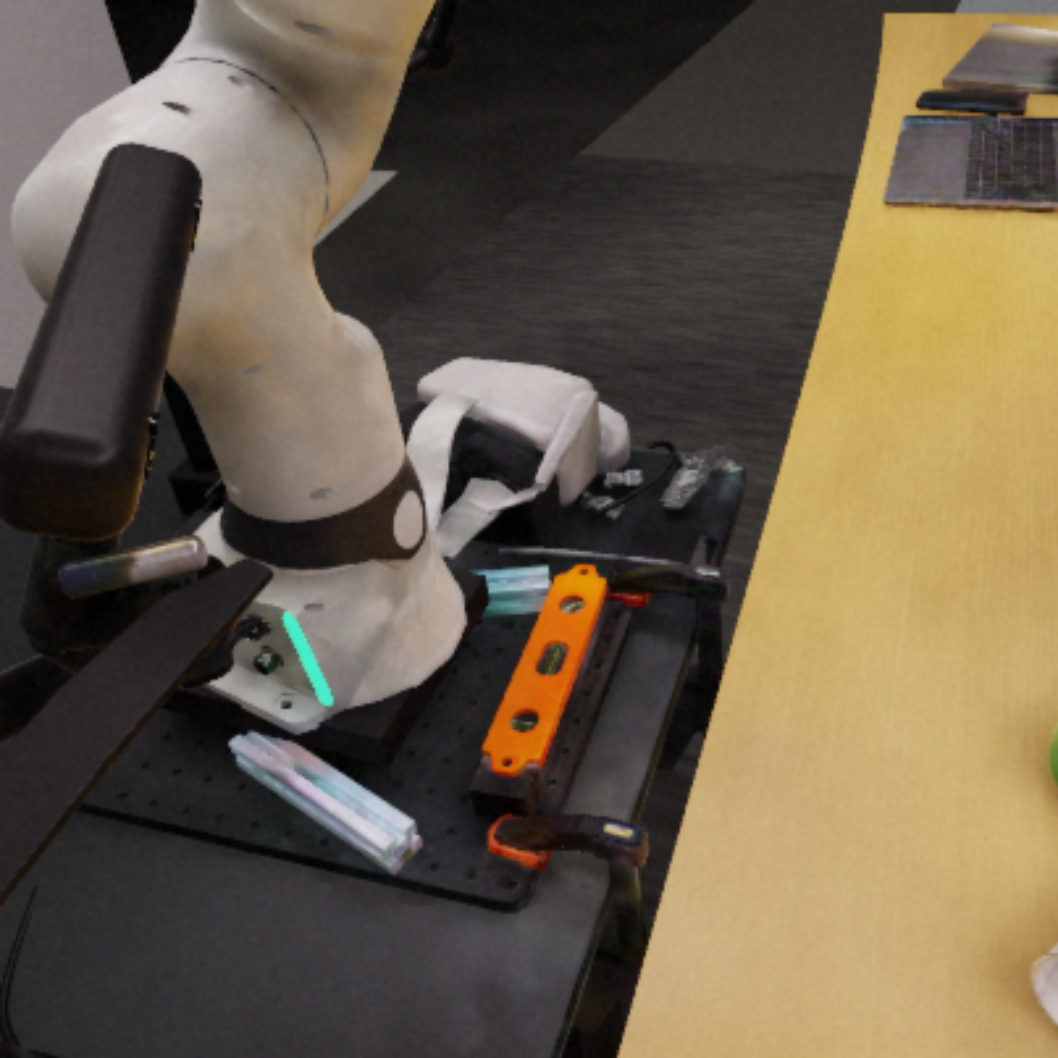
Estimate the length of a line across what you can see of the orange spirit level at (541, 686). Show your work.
True span ≈ 4.5 cm
Edges: (512, 676), (574, 698)
Span in pixels = √((574 − 512)² + (698 − 676)²) = 66 px
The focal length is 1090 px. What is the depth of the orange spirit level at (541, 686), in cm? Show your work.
Depth = focal length × true span / span in pixels = 1090 × 4.5 / 66 = 74.3 cm
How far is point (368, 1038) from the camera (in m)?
0.59
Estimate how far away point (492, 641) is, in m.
0.81
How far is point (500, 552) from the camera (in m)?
0.86
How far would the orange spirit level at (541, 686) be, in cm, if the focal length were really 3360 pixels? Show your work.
Depth = focal length × true span / span in pixels = 3360 × 4.5 / 66 = 229.1 cm
